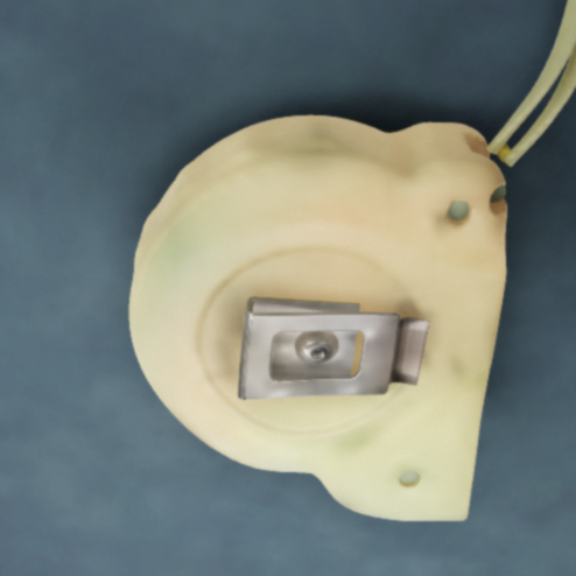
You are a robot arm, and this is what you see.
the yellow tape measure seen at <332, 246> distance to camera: 140 mm
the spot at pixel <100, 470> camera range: 209 mm
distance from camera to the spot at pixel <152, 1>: 154 mm
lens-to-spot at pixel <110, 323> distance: 188 mm
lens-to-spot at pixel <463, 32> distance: 159 mm
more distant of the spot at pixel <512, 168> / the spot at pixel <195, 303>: the spot at pixel <512, 168>
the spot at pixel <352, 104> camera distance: 165 mm
